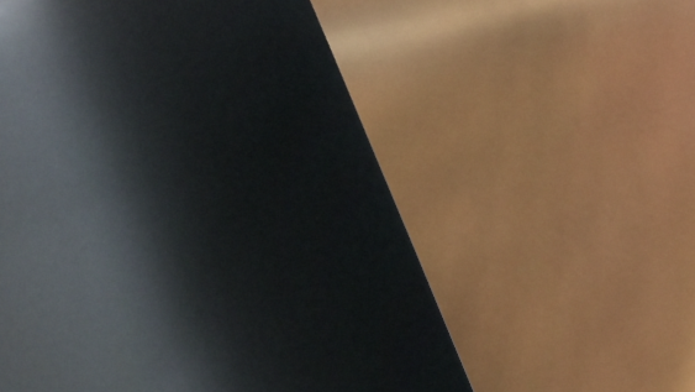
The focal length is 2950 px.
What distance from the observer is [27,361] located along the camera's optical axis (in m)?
0.505

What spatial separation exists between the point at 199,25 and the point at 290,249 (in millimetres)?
56

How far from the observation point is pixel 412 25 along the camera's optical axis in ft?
2.294

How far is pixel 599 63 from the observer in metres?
0.691

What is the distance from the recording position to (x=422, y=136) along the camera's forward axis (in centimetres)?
67.7

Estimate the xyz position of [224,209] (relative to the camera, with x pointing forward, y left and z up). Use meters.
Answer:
(0.527, 0.022, -0.002)

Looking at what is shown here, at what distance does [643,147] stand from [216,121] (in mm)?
163

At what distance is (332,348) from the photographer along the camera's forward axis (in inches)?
19.96

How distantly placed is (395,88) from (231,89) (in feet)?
0.477

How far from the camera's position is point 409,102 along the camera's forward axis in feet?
2.242

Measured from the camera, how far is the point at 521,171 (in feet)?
2.197

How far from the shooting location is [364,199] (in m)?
0.528

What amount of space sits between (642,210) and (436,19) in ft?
0.245

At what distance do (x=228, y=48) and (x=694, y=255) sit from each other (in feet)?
0.488

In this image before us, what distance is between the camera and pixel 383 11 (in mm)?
702

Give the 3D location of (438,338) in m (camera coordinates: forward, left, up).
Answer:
(0.509, -0.016, -0.025)

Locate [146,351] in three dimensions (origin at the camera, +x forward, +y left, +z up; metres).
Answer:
(0.507, 0.035, -0.027)
